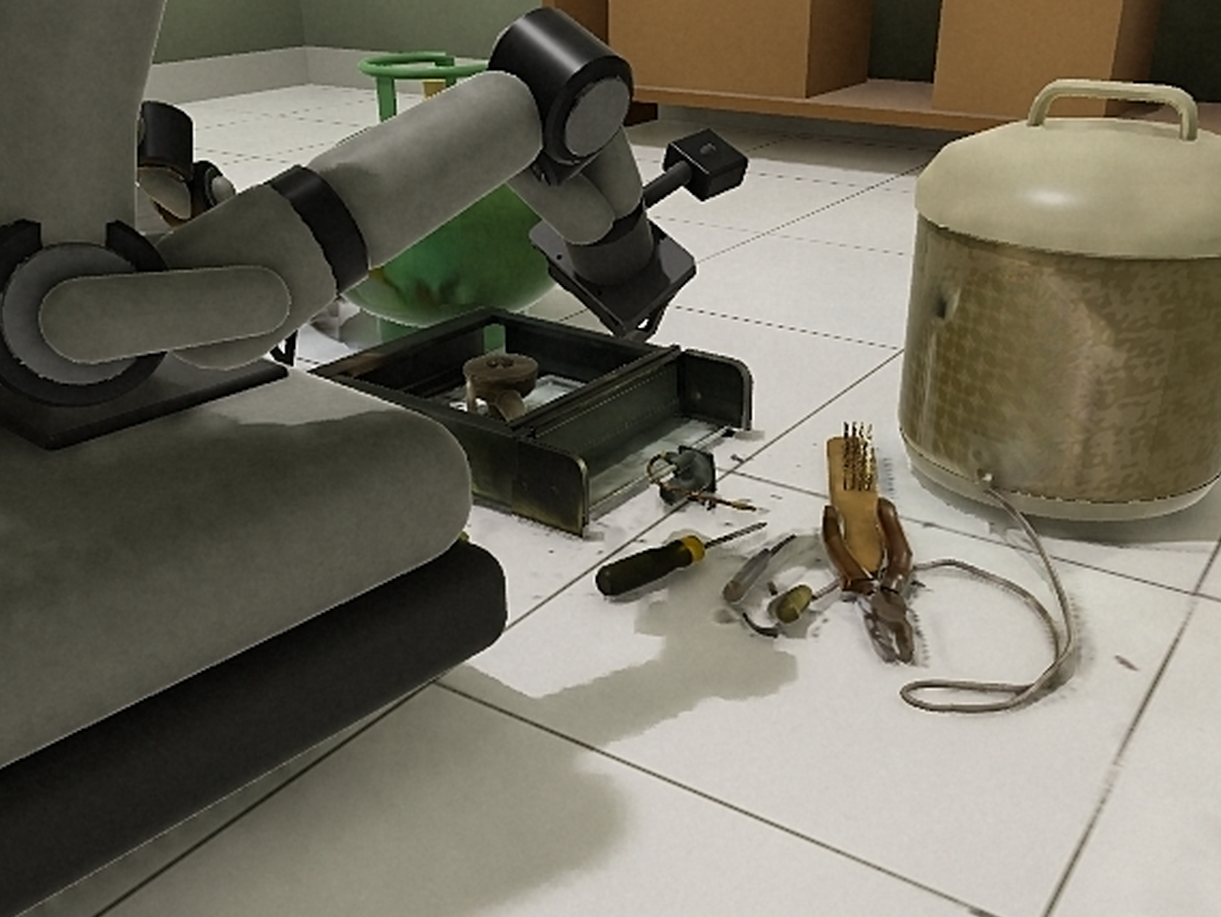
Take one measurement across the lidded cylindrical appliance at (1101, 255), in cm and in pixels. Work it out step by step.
Physical span ≈ 33.9 cm
Edges: (1081, 520), (1115, 81)
Apparent span = sqrt((1115 - 1081)^2 + (520 - 81)^2) = 440 px
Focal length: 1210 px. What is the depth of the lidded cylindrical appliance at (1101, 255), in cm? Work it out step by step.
Distance = focal length * physical span / apparent span = 1210 * 33.9 / 440 = 93.2 cm
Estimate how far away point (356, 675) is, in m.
0.646
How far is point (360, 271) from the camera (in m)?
0.603
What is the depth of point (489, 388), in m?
1.125
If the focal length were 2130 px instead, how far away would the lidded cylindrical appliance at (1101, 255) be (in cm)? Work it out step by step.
Distance = focal length * physical span / apparent span = 2130 * 33.9 / 440 = 164.1 cm
